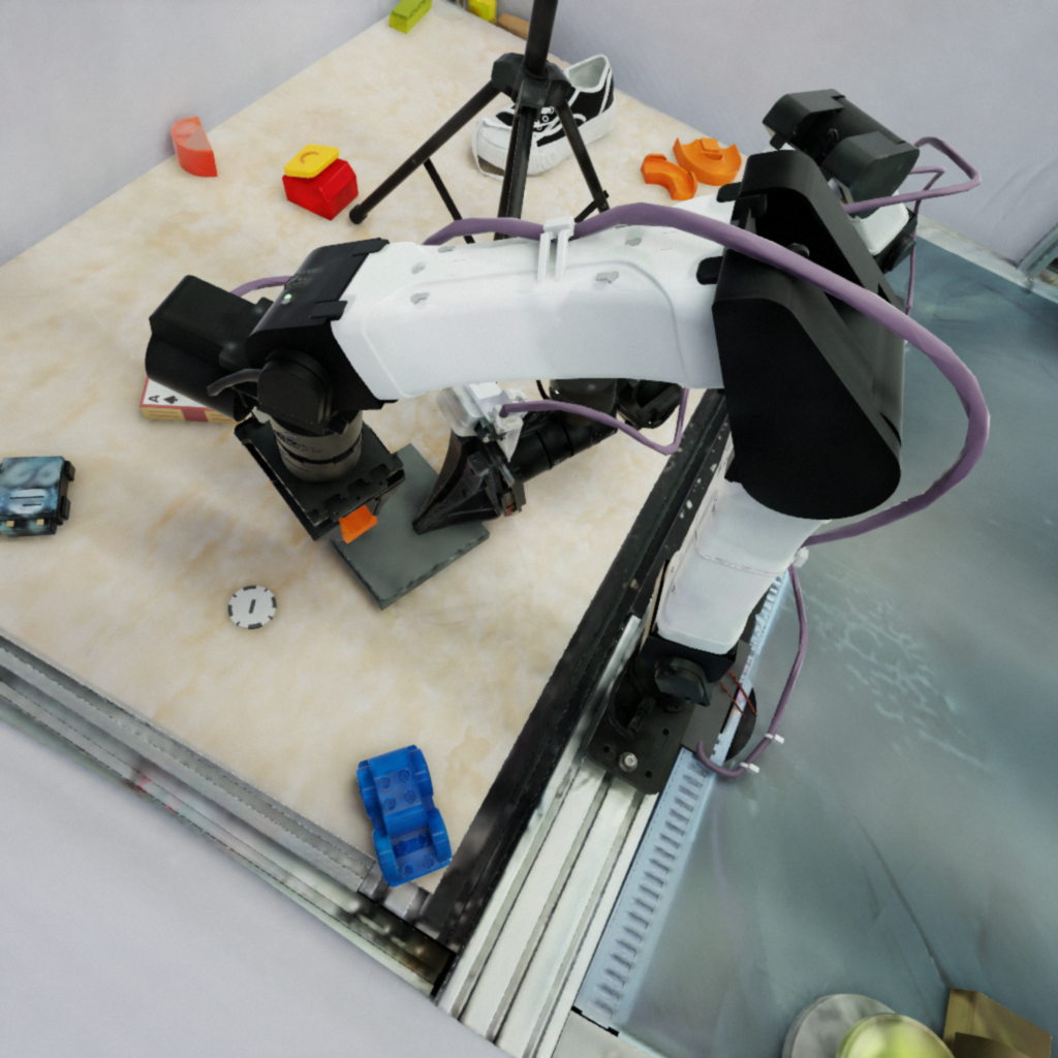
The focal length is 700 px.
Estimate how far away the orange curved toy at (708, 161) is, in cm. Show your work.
Physical span ≈ 9.9 cm
Edges: (677, 161), (741, 161)
Span in the image = 741 - 677 = 64 px
Depth = focal length * physical span / span in the image = 700 * 9.9 / 64 = 108.3 cm
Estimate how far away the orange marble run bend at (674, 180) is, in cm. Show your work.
Physical span ≈ 9.0 cm
Edges: (642, 162), (695, 193)
Span in the image = sqrt((695 - 642)^2 + (193 - 162)^2) = 61 px
Depth = focal length * physical span / span in the image = 700 * 9.0 / 61 = 103.3 cm
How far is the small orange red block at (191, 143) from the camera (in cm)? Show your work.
Physical span ≈ 6.9 cm
Edges: (185, 117), (200, 176)
Span in the image = sqrt((200 - 185)^2 + (176 - 117)^2) = 61 px
Depth = focal length * physical span / span in the image = 700 * 6.9 / 61 = 79.2 cm
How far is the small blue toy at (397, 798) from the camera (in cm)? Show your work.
Physical span ≈ 9.4 cm
Edges: (384, 753), (421, 876)
Span in the image = sqrt((421 - 384)^2 + (876 - 753)^2) = 128 px
Depth = focal length * physical span / span in the image = 700 * 9.4 / 128 = 51.4 cm
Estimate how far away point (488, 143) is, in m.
0.929
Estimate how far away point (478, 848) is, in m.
0.573
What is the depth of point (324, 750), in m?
0.573
